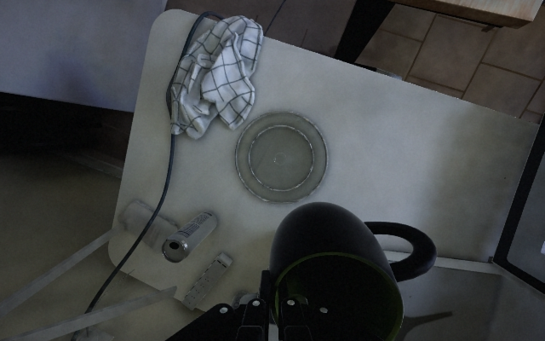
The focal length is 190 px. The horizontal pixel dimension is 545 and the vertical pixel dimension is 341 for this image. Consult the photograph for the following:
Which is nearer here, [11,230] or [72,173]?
[11,230]

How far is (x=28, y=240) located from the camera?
665 millimetres

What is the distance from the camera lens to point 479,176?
0.44 metres

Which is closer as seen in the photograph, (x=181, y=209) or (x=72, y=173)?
(x=181, y=209)

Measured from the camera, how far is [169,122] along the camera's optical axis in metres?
0.52

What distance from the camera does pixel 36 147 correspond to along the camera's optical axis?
3.652 ft

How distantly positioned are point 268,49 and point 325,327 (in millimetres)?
517

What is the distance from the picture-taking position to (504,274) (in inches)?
16.20

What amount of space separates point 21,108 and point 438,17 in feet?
8.24

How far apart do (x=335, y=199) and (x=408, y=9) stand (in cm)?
122.3

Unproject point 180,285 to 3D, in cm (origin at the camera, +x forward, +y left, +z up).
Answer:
(60.0, 28.7, -35.9)

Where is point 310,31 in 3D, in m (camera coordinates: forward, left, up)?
(1.111, -0.220, 0.804)

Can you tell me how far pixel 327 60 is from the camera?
1.456 feet

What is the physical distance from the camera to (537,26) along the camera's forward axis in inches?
37.93

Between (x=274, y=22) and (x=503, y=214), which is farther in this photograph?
(x=274, y=22)

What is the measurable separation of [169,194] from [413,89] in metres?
0.68

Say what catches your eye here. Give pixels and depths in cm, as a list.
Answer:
- silver can (189, 238): 41.6 cm
- checked white towel (215, 72): 42.4 cm
- round glass plate (266, 166): 49.0 cm
- long white bar (220, 262): 53.4 cm

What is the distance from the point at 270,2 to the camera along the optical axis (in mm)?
1116
